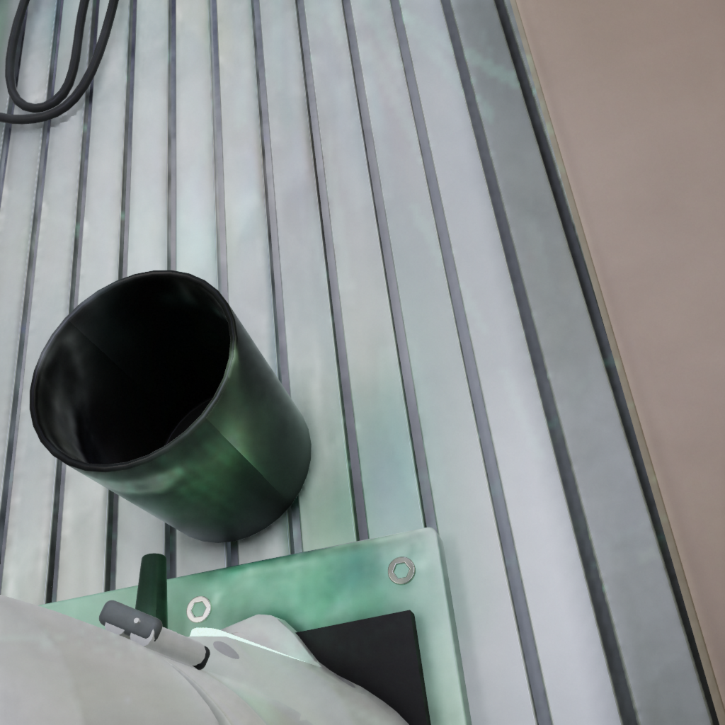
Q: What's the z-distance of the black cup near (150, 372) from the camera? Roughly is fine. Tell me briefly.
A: Somewhere near 16 in.
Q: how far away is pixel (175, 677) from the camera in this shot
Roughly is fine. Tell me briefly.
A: 7 in.
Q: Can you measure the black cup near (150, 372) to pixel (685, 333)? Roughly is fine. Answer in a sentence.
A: It comes to 10 in.
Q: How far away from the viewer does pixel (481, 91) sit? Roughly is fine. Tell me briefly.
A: Somewhere near 19 in.
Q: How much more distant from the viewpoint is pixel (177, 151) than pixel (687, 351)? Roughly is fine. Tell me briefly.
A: 12 in farther.
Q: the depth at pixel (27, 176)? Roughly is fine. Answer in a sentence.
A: I'd estimate 22 in.
